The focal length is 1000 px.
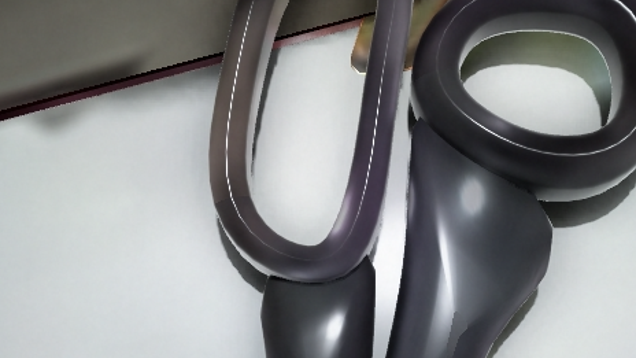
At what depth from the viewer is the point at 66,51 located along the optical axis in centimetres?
18.0

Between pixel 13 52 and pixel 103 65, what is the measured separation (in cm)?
1.7

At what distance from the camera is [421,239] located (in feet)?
0.51

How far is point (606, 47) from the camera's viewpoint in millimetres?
164

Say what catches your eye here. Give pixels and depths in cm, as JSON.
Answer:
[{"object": "black handled scissors", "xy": [466, 237], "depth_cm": 15.3}]

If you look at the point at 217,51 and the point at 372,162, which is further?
the point at 217,51

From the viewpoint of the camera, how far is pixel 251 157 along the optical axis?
167 mm

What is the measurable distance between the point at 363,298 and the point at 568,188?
0.04 m

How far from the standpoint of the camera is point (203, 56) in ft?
0.58

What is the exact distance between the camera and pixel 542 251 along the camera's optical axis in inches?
6.03

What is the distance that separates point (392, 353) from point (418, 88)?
1.65 inches

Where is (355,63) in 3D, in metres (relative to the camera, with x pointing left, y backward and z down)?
(-0.007, -0.177, -0.020)

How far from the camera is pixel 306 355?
5.94 inches

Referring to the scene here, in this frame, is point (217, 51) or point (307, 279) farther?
point (217, 51)

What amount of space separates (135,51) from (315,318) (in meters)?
0.06

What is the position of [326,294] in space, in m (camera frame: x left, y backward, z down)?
(-0.001, -0.154, 0.018)

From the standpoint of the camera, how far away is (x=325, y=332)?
0.15 metres
